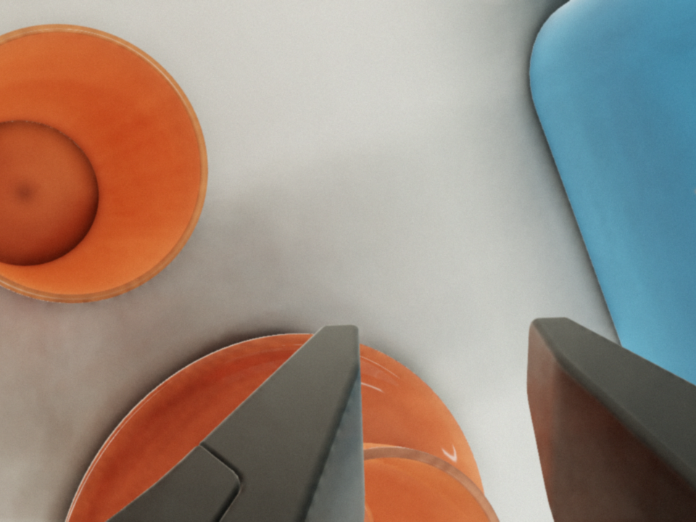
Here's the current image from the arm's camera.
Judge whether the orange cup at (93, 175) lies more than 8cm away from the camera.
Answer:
Yes
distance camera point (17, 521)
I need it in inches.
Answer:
7.3
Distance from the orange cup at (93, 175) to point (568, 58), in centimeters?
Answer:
11.3
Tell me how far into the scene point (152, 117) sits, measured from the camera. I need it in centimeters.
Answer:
15.9
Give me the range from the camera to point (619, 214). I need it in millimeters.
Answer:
230
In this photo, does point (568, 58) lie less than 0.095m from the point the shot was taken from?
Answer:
No
